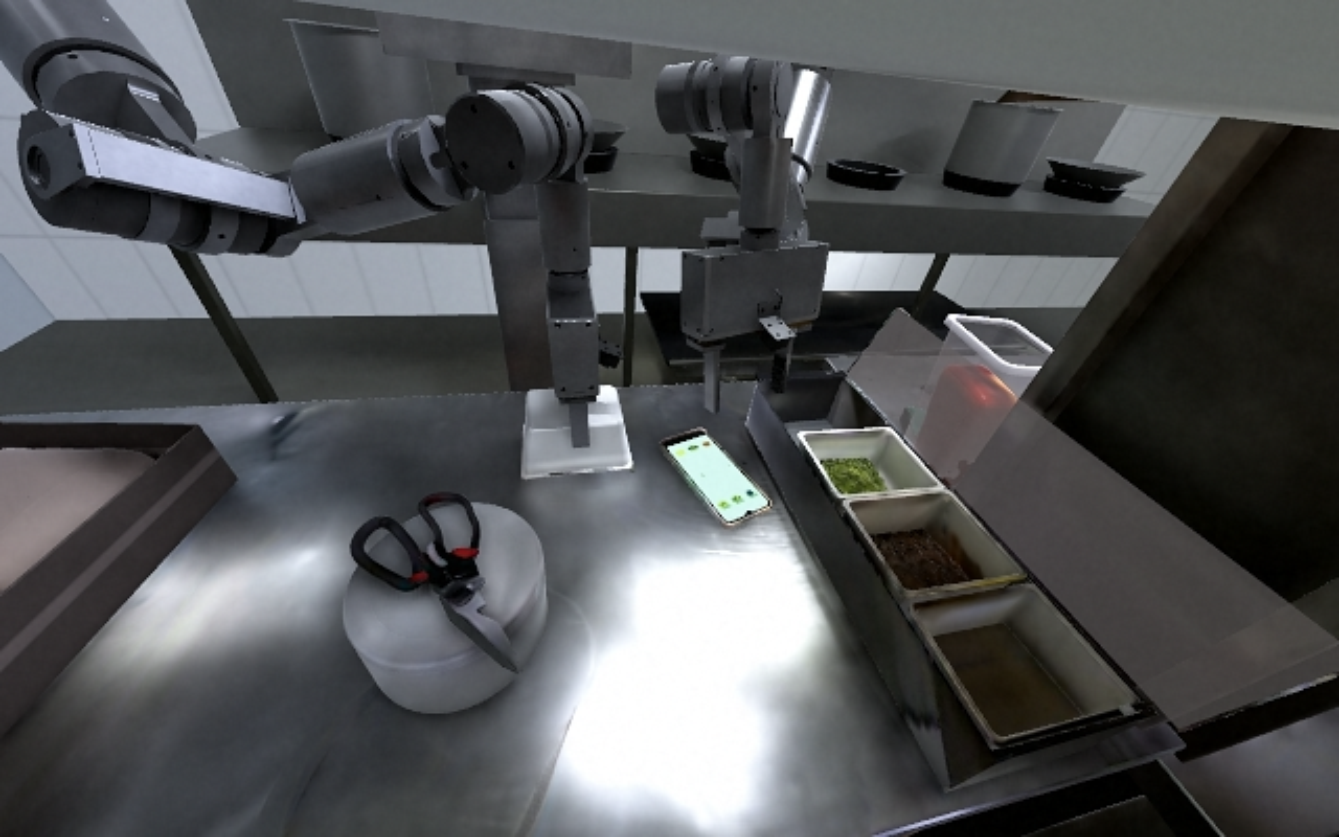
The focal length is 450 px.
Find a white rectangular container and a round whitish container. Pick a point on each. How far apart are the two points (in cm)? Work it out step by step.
White rectangular container: at (549, 434), depth: about 51.6 cm
Round whitish container: at (386, 609), depth: about 33.7 cm
Offset in the image plane: about 14.6 cm
Depth offset = 51.6 - 33.7 = 17.9 cm
Distance = sqrt(offset in the image plane^2 + depth offset^2) = sqrt(14.6^2 + 17.9^2) = 23.1 cm
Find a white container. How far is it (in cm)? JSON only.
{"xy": [932, 513], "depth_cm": 50.5}
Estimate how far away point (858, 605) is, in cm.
43.9
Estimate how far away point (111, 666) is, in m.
0.36
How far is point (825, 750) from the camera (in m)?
0.37
